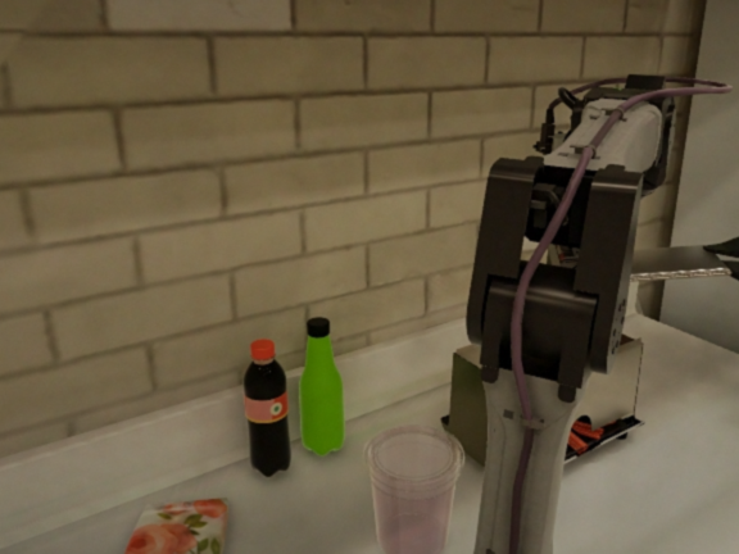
For the cola bottle at pixel x=261, y=377, the width is 5.1 cm.
Straight-line distance, the cola bottle at pixel x=261, y=377 to the silver metallic box at pixel x=669, y=268: 63.3 cm.
The distance from the camera to the silver metallic box at pixel x=669, y=268 comes out to 103.1 cm.
Edge to edge, the green soda bottle at pixel x=326, y=437 spans 5.9 cm.
The scene depth at the green soda bottle at pixel x=326, y=437 is 90.4 cm.
